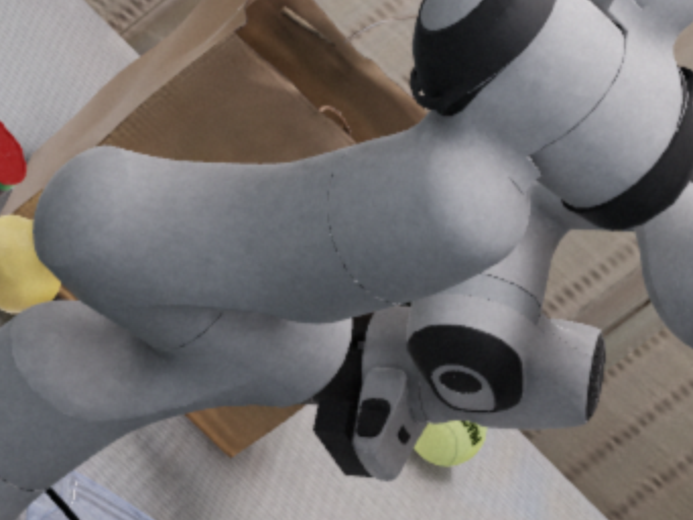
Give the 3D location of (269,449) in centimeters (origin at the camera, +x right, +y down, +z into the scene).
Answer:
(-6.3, 15.5, 426.4)

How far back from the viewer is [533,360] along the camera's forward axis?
152.84 inches

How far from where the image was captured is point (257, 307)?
349.3 cm

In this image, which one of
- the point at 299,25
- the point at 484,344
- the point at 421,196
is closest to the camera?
the point at 421,196

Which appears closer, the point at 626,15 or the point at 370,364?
the point at 626,15

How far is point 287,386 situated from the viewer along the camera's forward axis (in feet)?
11.84

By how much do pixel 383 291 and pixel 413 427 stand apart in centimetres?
56.9

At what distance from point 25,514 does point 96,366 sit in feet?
1.15

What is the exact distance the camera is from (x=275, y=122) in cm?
404.6

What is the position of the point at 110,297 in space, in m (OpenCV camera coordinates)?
(-0.159, 0.025, 3.530)

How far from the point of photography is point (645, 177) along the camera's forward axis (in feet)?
11.16

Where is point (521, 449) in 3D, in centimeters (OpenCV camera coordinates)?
(15.3, 16.6, 458.1)

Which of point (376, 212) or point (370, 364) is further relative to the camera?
point (370, 364)

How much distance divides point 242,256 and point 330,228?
3.21 inches

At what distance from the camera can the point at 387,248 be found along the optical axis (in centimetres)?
339.6

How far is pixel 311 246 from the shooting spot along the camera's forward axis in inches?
135.25

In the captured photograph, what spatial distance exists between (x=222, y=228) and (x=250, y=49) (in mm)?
545

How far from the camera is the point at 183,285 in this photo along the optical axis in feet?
11.49

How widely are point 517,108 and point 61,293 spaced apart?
2.841ft

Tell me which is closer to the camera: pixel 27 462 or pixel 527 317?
pixel 27 462

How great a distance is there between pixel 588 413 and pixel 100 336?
468 mm

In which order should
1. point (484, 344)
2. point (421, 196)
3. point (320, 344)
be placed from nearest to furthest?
point (421, 196) < point (320, 344) < point (484, 344)

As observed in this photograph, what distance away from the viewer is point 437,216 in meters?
3.37
